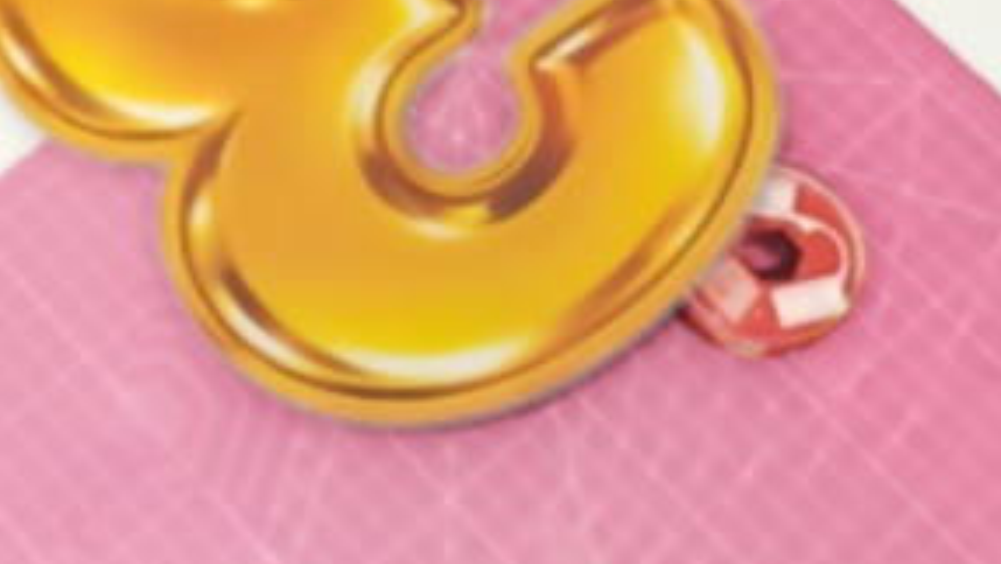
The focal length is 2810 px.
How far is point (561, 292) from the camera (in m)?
0.82
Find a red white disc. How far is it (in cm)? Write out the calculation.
Position in the image: (782, 306)
Edge pixels: (730, 353), (839, 196)
Apparent size = √((839 - 730)² + (353 - 196)²) = 191 px
Actual size ≈ 5.7 cm
Distance from the camera = focal length × actual size / apparent size = 2810 × 5.7 / 191 = 83.9 cm
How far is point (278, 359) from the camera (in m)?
0.81
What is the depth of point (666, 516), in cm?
80.4
